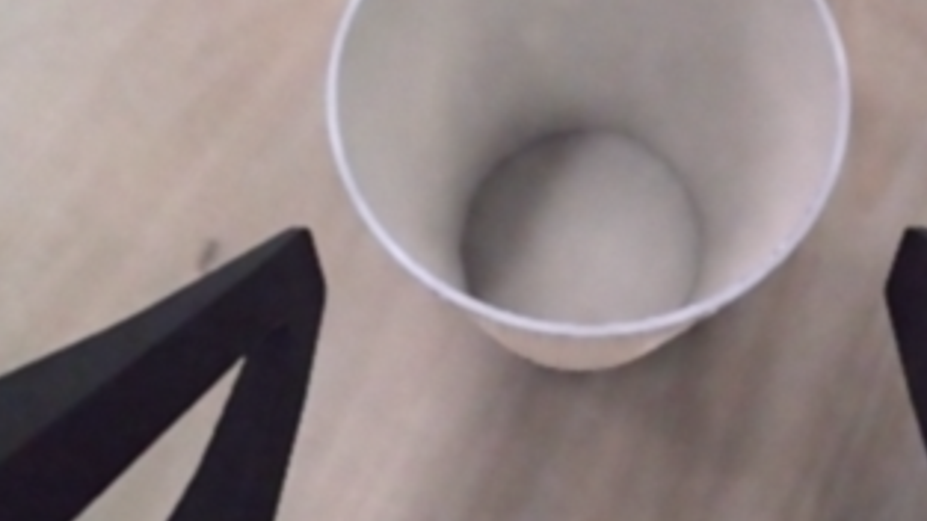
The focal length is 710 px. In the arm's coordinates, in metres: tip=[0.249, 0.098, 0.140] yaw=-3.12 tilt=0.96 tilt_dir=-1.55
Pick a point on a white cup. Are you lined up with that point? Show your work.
White cup: at (605, 155)
Where the gripper would land if lowered vertically: (592, 326)
Gap right in the picture: about 0.004 m
Gap up in the picture: about 0.047 m
Picture right, in the arm's axes = (cos(yaw), sin(yaw)) = (cos(-3.12), sin(-3.12)) = (-1.000, -0.022)
Picture up, in the arm's axes = (-sin(yaw), cos(yaw)) = (0.022, -1.000)
Move = gap right * picture right + gap up * picture up = 0.004 * (-1.000, -0.022) + 0.047 * (0.022, -1.000) = (-0.003, -0.047) m
Goal = tip + move = (0.249, 0.098) + (-0.003, -0.047) = (0.246, 0.051) m
Length of the move = sqrt((-0.003)^2 + (-0.047)^2) = 0.047 m
Lined up (within 0.02 m)? 0.047 >= 0.02, so no
